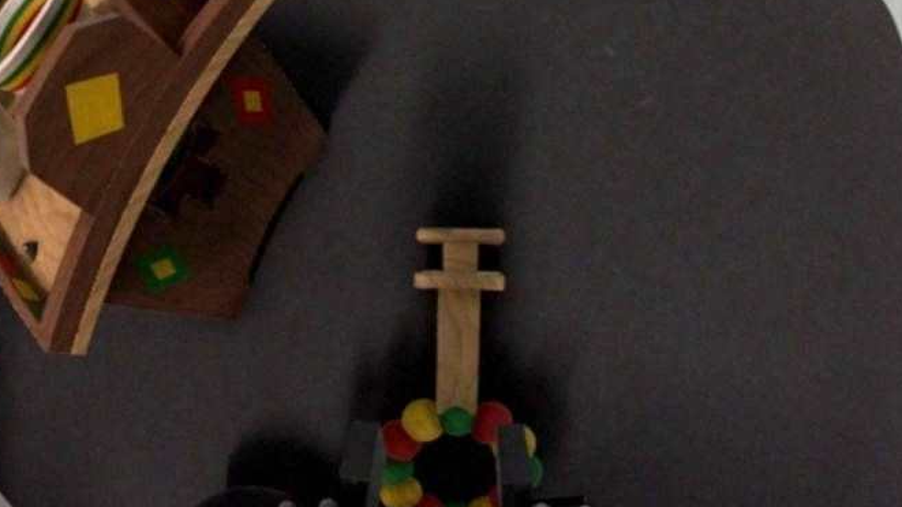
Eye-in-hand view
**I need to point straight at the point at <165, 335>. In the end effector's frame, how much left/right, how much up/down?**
137mm to the left, then 21mm down

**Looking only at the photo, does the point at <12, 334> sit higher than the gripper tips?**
yes

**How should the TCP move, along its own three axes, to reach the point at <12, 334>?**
298mm to the left, then 43mm down, then 47mm forward

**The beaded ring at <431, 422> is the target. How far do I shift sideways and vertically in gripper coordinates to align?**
4mm to the left, then 18mm down

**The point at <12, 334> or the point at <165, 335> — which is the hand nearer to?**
the point at <165, 335>

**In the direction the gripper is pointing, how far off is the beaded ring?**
22mm

